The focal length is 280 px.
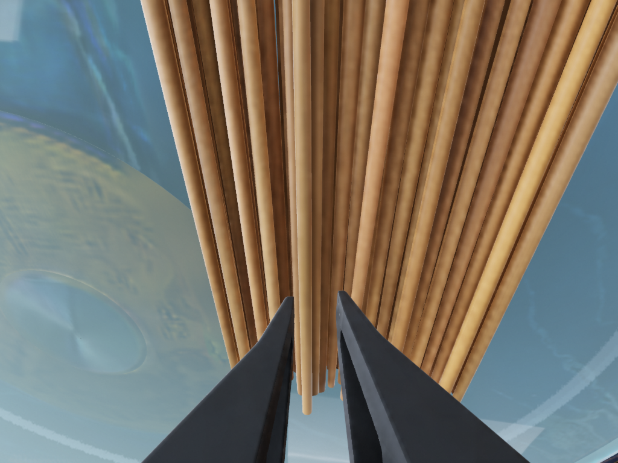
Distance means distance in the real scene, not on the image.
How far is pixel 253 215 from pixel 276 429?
8.4 centimetres

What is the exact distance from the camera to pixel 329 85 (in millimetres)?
105

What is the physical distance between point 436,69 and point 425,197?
0.046 m

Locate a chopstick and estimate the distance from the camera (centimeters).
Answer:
(391, 28), 8.8 centimeters

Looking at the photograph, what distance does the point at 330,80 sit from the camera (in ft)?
0.341

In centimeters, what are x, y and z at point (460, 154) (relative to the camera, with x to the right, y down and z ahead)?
(6.0, -3.1, 11.1)

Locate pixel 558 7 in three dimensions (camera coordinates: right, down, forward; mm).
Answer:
(77, -70, 87)

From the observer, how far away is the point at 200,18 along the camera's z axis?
3.87 inches

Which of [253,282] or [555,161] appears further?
[253,282]

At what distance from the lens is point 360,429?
84mm

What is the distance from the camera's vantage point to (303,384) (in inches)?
7.12

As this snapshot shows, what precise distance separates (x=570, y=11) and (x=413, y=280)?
0.358 feet

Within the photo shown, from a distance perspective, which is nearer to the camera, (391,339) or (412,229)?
(412,229)

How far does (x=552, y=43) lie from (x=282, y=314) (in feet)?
0.414

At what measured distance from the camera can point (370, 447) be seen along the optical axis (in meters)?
0.082

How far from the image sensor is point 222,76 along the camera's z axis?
0.101 m

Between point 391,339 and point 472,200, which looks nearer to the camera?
point 472,200

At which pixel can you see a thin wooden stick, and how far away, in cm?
(350, 48), 9.7 cm

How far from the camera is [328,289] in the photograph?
0.515ft
